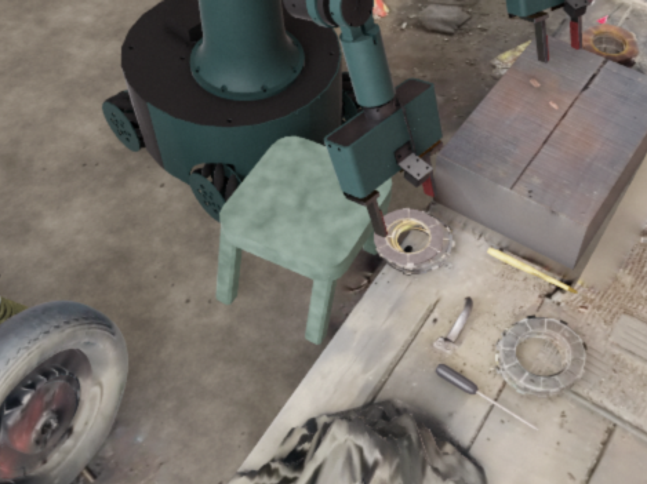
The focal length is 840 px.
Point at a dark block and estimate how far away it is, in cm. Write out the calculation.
Position in the image: (606, 109)
Opposite edges: (477, 105), (628, 181)
Size in the image = sqrt((628 - 477)^2 + (181 - 105)^2) = 169 px
Actual size ≈ 24.3 cm
Distance = focal length * actual size / size in the image = 840 * 24.3 / 169 = 120.8 cm
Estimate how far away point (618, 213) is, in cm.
123.3
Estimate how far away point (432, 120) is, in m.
1.040
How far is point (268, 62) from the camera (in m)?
1.780
